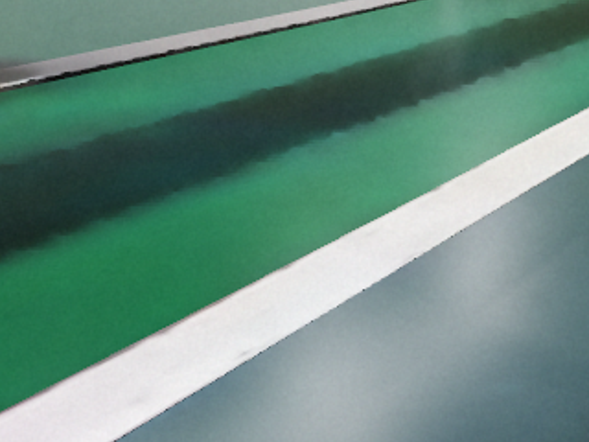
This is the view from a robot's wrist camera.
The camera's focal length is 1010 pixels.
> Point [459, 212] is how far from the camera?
53.8cm
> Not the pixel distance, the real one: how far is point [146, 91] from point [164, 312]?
36.0cm
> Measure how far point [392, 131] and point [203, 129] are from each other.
12.8cm
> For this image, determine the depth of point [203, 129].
67.3cm
